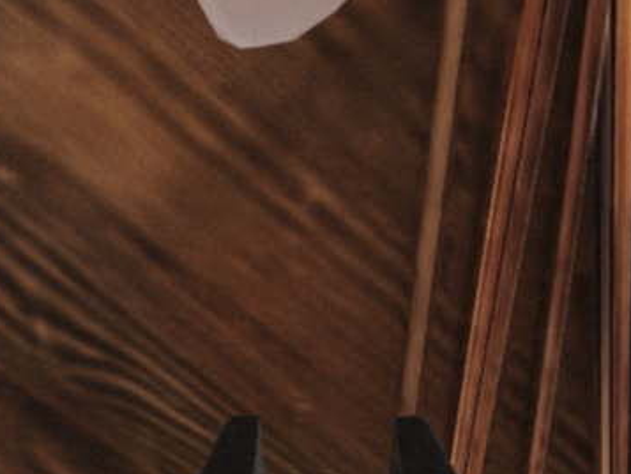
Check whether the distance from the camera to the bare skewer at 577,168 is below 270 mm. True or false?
true
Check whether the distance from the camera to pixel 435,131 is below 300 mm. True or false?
true
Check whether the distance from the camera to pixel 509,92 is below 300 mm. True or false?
true
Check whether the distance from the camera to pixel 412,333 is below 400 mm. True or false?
true
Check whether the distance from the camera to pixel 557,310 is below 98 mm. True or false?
false
